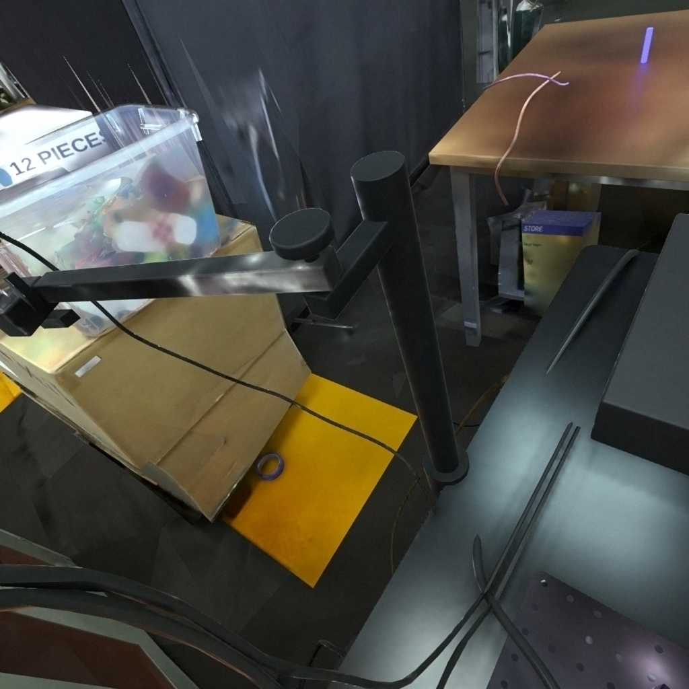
* **depth reading for the surface at (424, 461):** 23 inches
* **closest to lens, the surface at (180, 275) or the surface at (110, 405):** the surface at (180, 275)
* **camera range to the surface at (313, 665):** 44 inches
* **greater camera distance (the surface at (178, 632), the surface at (391, 381)):** the surface at (391, 381)
* **est. distance the surface at (110, 405) to the surface at (391, 381):** 38 inches
* **est. distance the surface at (178, 632) to the surface at (424, 461):** 19 inches
